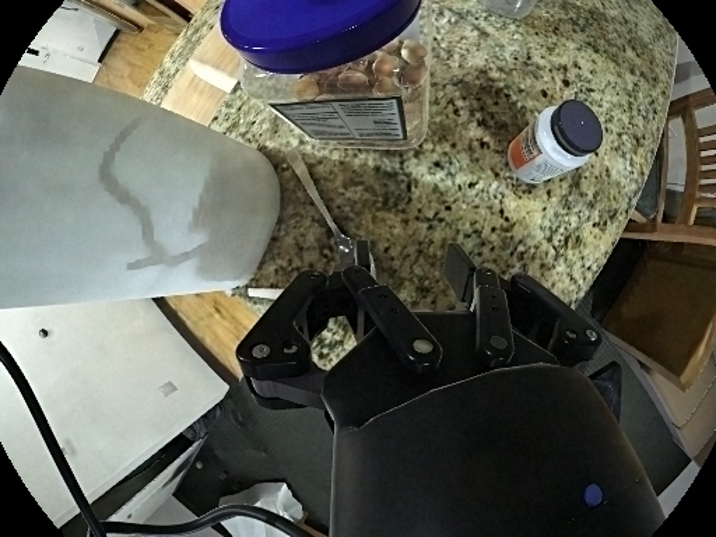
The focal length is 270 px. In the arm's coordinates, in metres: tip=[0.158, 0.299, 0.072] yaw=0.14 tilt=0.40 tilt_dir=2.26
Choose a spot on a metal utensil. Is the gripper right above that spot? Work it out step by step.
Metal utensil: pixel (292, 154)
Spot straight below the gripper: (410, 246)
Error right in the picture ≈ -0.126 m
Error up in the picture ≈ 0.096 m
Picture right, in the arm's axes = (cos(yaw), sin(yaw)) = (cos(0.14), sin(0.14)) = (0.990, 0.140)
Picture up, in the arm's axes = (-sin(yaw), cos(yaw)) = (-0.140, 0.990)
Move = error right × picture right + error up × picture up = -0.126 × (0.990, 0.140) + 0.096 × (-0.140, 0.990) = (-0.138, 0.077) m
Target = tip + move = (0.158, 0.299) + (-0.138, 0.077) = (0.020, 0.376) m
Distance to move = √((-0.138)² + 0.077²) = 0.158 m
Lined up (within 0.02 m)? 0.158 ≥ 0.02, so no
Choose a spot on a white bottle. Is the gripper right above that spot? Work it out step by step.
White bottle: pixel (534, 143)
Spot straight below the gripper: (410, 246)
Error right in the picture ≈ 0.097 m
Error up in the picture ≈ 0.087 m
Picture right, in the arm's axes = (cos(yaw), sin(yaw)) = (cos(0.14), sin(0.14)) = (0.990, 0.140)
Picture up, in the arm's axes = (-sin(yaw), cos(yaw)) = (-0.140, 0.990)
Move = error right × picture right + error up × picture up = 0.097 × (0.990, 0.140) + 0.087 × (-0.140, 0.990) = (0.084, 0.100) m
Target = tip + move = (0.158, 0.299) + (0.084, 0.100) = (0.242, 0.399) m
Distance to move = √(0.084² + 0.100²) = 0.131 m
Lined up (within 0.02 m)? 0.131 ≥ 0.02, so no
